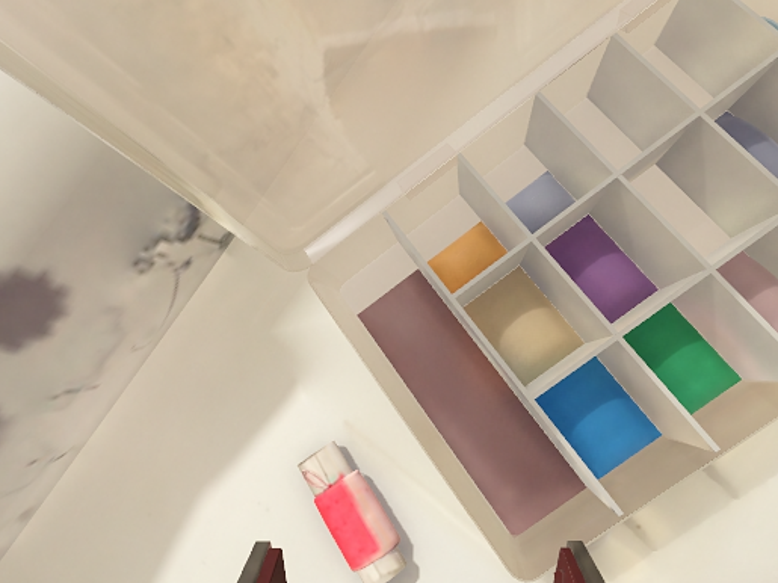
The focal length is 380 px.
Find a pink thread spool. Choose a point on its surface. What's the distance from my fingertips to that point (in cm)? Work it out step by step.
Where the fingertips would meet: at (418, 576), depth ≈ 9.4 cm
Pink thread spool: at (375, 568), depth ≈ 13.6 cm
Forward = object depth - fingertip depth = 13.6 - 9.4 = 4.2 cm
Right of the fingertips ≈ -1.4 cm
Down from the fingertips ≈ 2.6 cm
Straight-line distance = √(forward² + right² + down²) = √(4.2² + (-1.4)² + 2.6²) = 5.1 cm
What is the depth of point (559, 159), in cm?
14.2
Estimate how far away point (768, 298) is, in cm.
12.5
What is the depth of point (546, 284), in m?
0.138
